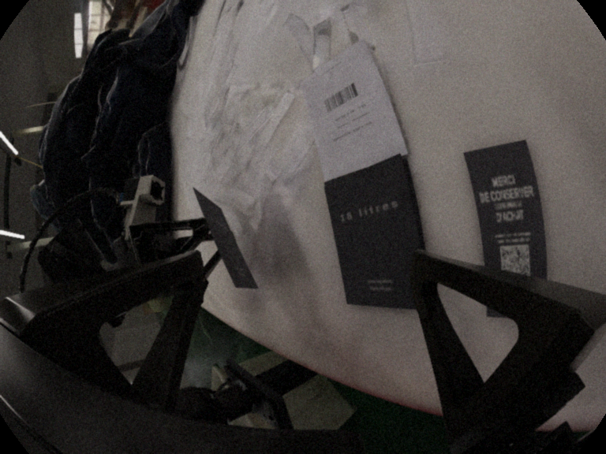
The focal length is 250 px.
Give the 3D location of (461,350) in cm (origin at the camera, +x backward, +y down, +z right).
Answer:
(-6.5, 4.3, 5.5)

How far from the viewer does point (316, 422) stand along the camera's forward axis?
102.1 centimetres

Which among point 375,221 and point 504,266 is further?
point 375,221

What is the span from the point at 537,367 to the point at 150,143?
0.734 metres

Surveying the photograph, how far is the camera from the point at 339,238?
0.611 ft

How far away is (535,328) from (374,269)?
0.135 meters

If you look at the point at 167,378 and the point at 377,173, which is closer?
the point at 167,378

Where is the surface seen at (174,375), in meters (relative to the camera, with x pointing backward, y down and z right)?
(-0.062, 0.048, -0.042)

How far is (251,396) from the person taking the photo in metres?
0.354

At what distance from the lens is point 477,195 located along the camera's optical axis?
0.355 feet

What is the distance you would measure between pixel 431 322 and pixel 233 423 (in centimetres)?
173.1

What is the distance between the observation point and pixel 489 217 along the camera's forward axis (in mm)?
104

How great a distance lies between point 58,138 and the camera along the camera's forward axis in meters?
0.430

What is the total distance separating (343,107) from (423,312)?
15.0cm

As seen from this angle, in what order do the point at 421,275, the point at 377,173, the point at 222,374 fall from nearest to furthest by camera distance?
the point at 421,275
the point at 377,173
the point at 222,374

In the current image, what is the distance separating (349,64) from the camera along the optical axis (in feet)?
0.506

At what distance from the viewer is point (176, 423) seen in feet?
0.044

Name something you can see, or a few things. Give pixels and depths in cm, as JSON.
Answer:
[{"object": "narrow dark grey tag", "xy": [488, 168], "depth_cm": 10.1}]
